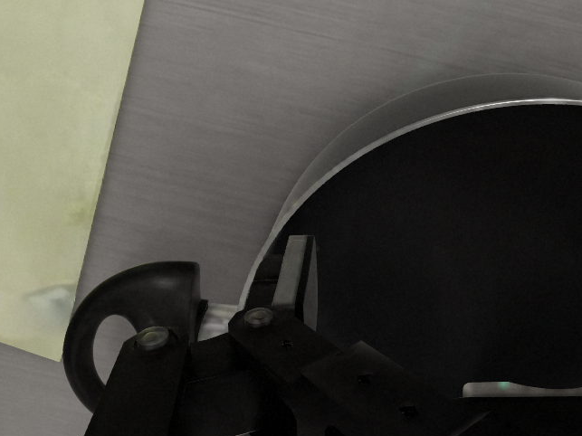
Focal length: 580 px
- Is the spot at (541, 320) positioned to the left or right of the gripper in this frame?
= right
- Do we move right or left to line up with the spot at (269, 105)?
= left
- How far does the arm still need to advance before the fingertips are even with the spot at (269, 105)? Use mm. Leave out the unit.
= 161
- I need the approach-axis distance from the fingertips to the spot at (541, 320). Use mm. Leave out the unit.
= 146
